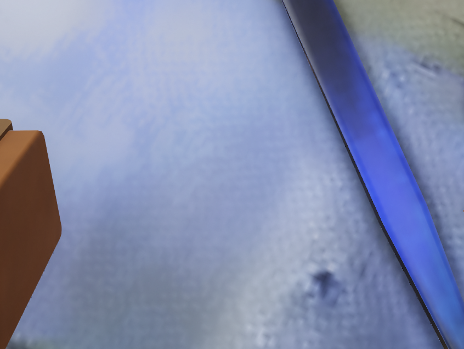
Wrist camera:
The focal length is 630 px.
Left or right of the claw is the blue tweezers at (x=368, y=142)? Right
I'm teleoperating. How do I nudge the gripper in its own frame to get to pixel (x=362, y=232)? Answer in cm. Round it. Right by 2 cm; down by 4 cm; forward by 5 cm
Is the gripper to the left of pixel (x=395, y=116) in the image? Yes
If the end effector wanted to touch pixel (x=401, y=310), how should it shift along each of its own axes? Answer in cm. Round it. Right by 3 cm; down by 5 cm; forward by 4 cm
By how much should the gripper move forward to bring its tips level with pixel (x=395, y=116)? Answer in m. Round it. 0.06 m
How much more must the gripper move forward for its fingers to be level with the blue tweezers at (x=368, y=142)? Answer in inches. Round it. 2 in
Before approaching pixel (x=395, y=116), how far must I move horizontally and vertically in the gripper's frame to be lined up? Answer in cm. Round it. Right by 3 cm; down by 2 cm
